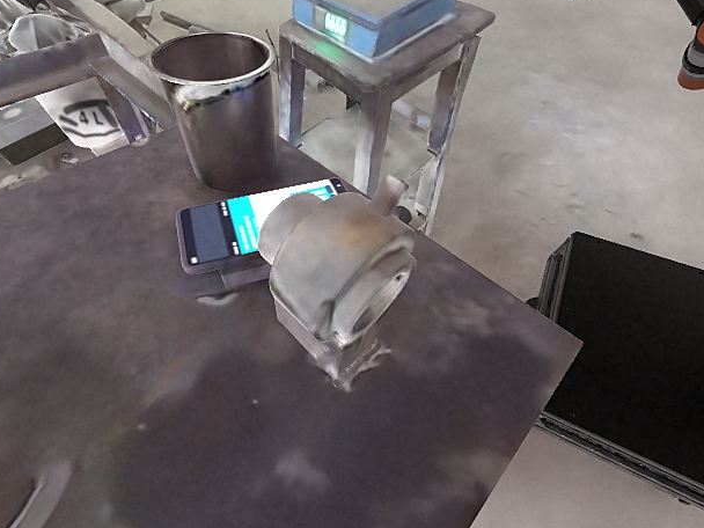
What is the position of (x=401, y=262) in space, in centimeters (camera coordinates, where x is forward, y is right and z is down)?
(15.8, 2.1, 0.0)

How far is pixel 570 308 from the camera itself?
825 millimetres

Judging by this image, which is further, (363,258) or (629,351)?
(629,351)

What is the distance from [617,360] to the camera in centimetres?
76.1

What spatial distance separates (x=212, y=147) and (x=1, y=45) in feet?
2.553

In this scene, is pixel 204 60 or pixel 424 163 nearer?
pixel 204 60

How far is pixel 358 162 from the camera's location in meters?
0.743

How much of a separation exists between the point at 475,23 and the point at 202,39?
1.972 feet

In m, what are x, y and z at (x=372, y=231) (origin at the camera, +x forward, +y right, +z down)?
(0.151, 0.007, -0.015)

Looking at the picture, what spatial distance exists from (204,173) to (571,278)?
896 mm

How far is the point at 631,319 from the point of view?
817 millimetres

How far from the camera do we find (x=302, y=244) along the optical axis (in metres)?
0.151

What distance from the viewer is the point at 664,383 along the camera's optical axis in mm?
739

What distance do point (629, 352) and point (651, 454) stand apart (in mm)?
203

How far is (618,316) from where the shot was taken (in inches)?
32.25

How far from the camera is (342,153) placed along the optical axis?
0.953m

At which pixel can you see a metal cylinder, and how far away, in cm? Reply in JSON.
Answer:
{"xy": [219, 137], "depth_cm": 28.9}

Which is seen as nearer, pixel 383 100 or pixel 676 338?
pixel 383 100
